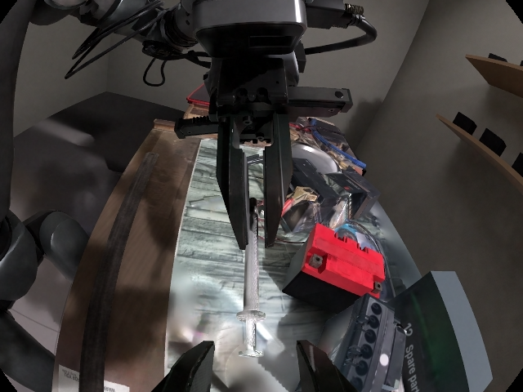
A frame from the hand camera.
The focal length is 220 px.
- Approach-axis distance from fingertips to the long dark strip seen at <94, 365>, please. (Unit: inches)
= 1.2
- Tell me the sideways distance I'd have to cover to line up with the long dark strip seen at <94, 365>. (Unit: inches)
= 6.6 to the left
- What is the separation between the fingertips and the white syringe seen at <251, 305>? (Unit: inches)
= 0.8
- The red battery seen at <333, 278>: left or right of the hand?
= right
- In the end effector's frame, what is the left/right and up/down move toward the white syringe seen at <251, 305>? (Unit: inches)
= 0.1 to the left, 0.8 up
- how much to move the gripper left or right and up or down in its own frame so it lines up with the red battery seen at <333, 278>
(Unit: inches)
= 3.3 to the right, 1.6 down
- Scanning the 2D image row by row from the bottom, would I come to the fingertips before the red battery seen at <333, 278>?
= yes
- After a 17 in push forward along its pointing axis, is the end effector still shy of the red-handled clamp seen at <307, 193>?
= no
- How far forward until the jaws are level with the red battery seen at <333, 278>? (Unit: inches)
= 5.5
